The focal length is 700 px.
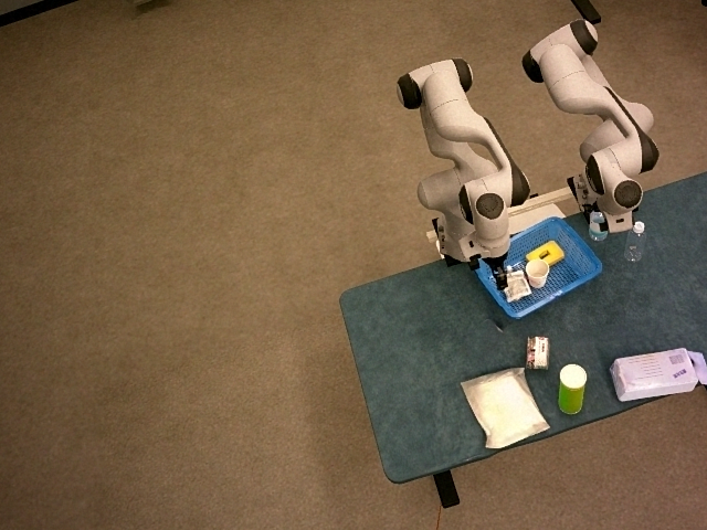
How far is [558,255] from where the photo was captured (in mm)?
2304

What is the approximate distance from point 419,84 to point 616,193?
605mm

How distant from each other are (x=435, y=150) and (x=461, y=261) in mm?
463

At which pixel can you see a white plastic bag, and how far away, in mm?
[506,398], 2067 mm

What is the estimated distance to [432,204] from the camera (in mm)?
2123

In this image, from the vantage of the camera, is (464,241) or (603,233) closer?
(464,241)

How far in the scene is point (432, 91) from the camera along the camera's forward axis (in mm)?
1857

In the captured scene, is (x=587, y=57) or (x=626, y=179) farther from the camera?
(x=587, y=57)

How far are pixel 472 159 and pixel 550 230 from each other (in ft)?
1.421

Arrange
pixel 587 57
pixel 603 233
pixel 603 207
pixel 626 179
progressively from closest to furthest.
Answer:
pixel 626 179, pixel 603 207, pixel 587 57, pixel 603 233

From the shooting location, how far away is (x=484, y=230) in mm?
1738

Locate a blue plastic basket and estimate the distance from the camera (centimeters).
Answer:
[491,287], 221.0 centimeters

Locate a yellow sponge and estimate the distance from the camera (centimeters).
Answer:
(555, 251), 231.6 centimeters

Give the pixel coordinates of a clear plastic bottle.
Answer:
(637, 250)

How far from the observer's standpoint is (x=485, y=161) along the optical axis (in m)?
2.109

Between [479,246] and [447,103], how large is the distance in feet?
1.269

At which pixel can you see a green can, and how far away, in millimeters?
(568, 406), 2001 millimeters

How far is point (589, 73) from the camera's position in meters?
2.027

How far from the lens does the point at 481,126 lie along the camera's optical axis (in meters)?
1.826

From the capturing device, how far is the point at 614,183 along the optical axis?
5.803 ft

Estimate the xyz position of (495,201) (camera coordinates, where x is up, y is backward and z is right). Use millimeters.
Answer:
(157, -1718, 351)

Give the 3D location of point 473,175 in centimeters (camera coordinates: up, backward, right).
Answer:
(27.0, -208.9, 36.0)
